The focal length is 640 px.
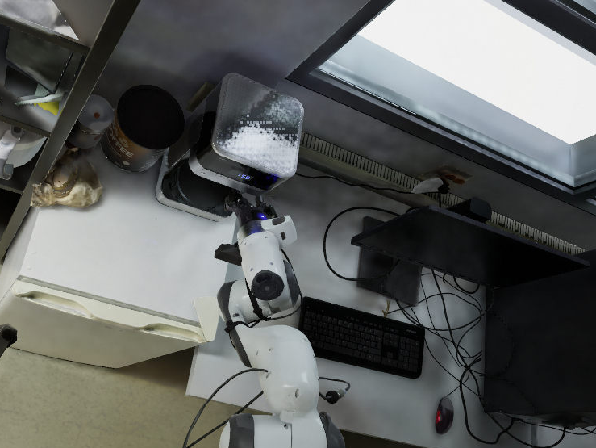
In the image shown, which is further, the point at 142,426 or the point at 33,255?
the point at 142,426

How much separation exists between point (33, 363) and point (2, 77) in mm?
1243

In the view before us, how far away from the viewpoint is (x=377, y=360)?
1938 millimetres

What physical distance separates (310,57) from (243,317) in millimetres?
633

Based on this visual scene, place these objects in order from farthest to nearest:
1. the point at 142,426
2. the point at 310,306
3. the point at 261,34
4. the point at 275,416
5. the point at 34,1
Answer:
the point at 142,426
the point at 310,306
the point at 261,34
the point at 275,416
the point at 34,1

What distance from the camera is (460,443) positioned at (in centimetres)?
204.5

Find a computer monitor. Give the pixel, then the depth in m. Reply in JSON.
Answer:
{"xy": [464, 243], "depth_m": 1.702}

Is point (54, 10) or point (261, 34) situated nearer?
point (54, 10)

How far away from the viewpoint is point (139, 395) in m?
2.251

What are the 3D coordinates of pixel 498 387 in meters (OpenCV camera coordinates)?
(0.642, 0.525, 2.101)

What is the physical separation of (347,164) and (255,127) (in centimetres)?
61.8

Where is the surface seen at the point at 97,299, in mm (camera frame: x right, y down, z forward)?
(-461, 175, 1446)

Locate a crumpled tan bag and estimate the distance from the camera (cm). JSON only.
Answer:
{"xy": [71, 190], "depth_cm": 141.0}

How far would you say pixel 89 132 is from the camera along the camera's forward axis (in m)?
1.395

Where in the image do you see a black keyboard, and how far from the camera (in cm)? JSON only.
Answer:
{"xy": [383, 354], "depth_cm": 195.6}

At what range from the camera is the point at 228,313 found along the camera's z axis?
1335 millimetres

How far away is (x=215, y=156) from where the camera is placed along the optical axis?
1.300 m

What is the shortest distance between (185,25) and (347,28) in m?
0.354

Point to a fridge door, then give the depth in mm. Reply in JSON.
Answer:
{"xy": [115, 326], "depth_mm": 1478}

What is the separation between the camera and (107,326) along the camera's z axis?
1.491 metres

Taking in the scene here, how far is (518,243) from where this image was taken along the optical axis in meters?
1.664
